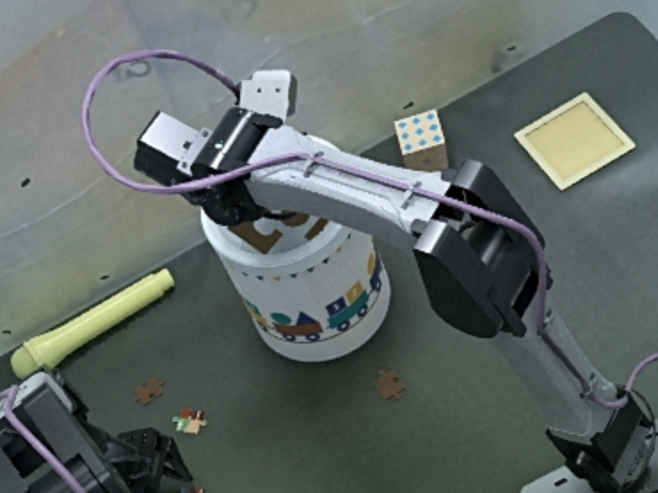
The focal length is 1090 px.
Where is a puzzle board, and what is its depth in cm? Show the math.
Position in the image: (585, 150)
Endpoints: (537, 163), (611, 119)
Span in the image = √((611 − 537)² + (163 − 119)²) = 86 px
True span ≈ 11.0 cm
Depth = focal length × true span ÷ span in the image = 1090 × 11.0 ÷ 86 = 139.4 cm
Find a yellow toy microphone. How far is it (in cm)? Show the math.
Position in the image: (139, 292)
Endpoints: (12, 369), (174, 281)
Span in the image = √((174 − 12)² + (369 − 281)²) = 184 px
True span ≈ 24.5 cm
Depth = focal length × true span ÷ span in the image = 1090 × 24.5 ÷ 184 = 145.1 cm
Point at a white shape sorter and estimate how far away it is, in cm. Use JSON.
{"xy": [294, 250], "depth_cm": 118.5}
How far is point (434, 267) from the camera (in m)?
0.862
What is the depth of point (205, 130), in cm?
102.7
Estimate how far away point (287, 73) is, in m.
1.095
